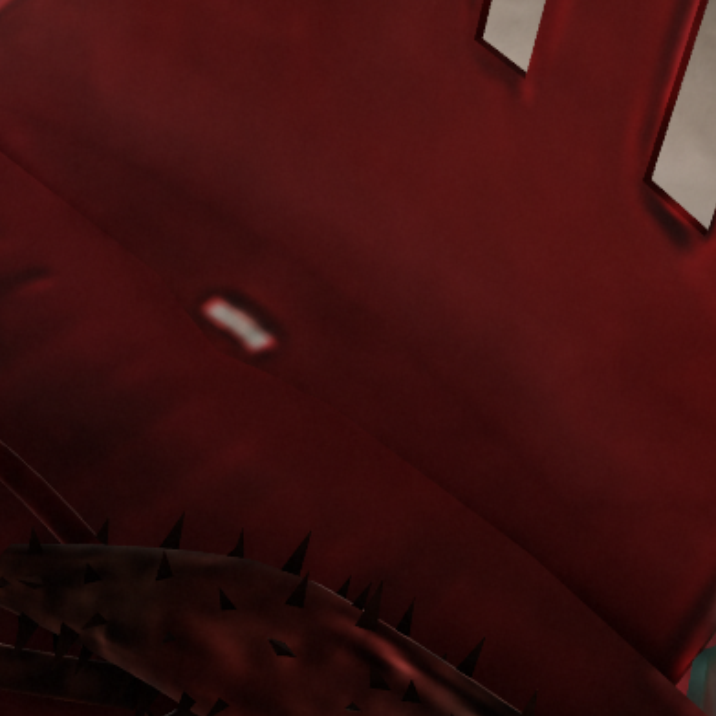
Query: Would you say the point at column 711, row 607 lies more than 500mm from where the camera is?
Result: Nope.
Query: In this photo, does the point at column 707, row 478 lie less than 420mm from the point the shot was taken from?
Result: Yep.
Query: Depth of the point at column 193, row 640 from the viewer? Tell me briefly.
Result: The point at column 193, row 640 sits about 235mm away.
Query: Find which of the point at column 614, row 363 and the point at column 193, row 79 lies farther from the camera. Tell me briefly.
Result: Farther: the point at column 193, row 79
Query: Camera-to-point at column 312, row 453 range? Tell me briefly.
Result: Estimated at 304mm.
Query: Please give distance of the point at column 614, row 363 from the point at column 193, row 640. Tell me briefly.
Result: It's about 109mm.
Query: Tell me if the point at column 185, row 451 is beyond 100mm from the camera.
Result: Yep.
